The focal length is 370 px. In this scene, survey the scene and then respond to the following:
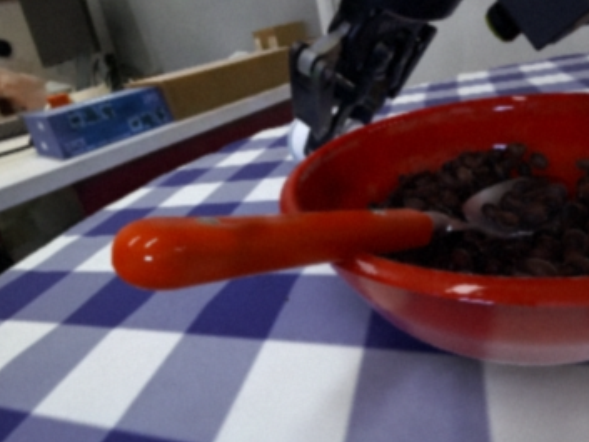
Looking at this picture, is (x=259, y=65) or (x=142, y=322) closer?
(x=142, y=322)

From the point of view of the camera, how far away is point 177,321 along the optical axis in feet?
0.603

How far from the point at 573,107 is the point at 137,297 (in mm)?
240

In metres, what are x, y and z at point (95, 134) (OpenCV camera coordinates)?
(-0.320, -0.142, 0.639)

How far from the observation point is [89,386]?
6.36 inches

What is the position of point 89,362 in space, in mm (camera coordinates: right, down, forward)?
(-88, 61, 174)

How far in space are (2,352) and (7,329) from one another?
0.022 metres

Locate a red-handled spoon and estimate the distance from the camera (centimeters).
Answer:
[307, 236], 8.2 centimeters

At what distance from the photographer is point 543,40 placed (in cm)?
12.4

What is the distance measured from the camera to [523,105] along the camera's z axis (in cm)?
18.0

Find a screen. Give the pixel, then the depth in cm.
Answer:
(65, 0), 137.8 cm

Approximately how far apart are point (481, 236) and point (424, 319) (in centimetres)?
7.3

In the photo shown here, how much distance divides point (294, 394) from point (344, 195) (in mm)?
93

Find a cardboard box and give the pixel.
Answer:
(214, 92)

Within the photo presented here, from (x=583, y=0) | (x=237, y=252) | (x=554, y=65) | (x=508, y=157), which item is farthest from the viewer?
(x=554, y=65)

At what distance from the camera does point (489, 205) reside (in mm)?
163

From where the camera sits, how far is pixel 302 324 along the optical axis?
16.0 centimetres

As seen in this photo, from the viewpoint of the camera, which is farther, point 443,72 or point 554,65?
point 443,72

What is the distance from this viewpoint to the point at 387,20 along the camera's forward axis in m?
0.206

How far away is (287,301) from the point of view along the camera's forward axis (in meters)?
0.176

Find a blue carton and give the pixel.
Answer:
(100, 105)
